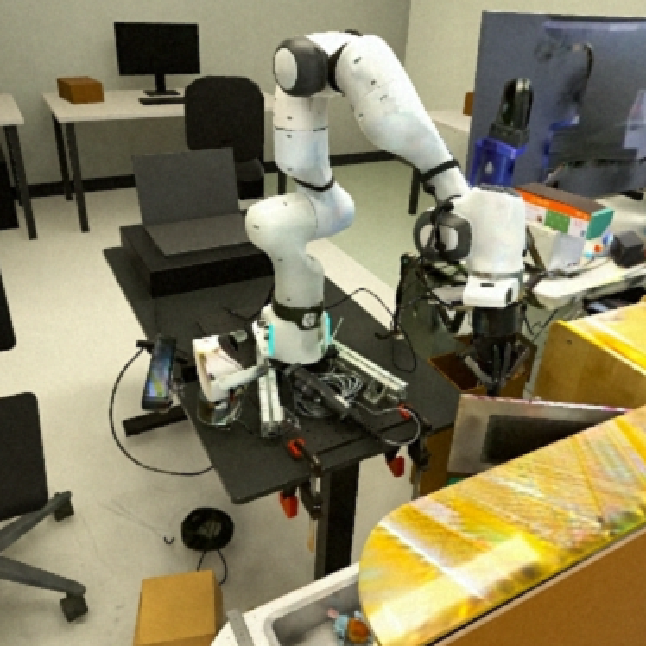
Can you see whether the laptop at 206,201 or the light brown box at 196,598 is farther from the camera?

laptop

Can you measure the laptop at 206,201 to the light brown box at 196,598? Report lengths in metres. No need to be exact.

1.2

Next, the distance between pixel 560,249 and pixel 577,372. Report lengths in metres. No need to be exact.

1.0

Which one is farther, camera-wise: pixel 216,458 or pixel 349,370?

pixel 349,370

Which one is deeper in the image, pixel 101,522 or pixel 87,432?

pixel 87,432

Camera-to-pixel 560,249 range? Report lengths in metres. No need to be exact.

2.0

